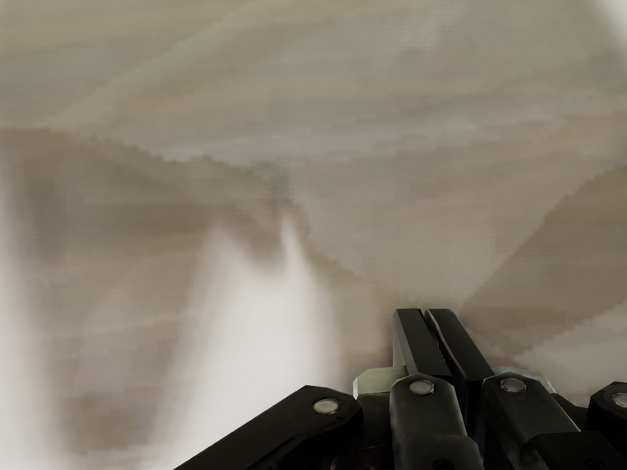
what depth is point (16, 445) at
(in m) Format: JSON
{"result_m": 0.163}
what depth is point (535, 98) at
(in m) Format: JSON
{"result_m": 0.247}
what depth is point (610, 468) at
(in m) Format: JSON
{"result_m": 0.096}
what depth is point (272, 414) at
(in m) Format: JSON
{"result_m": 0.116}
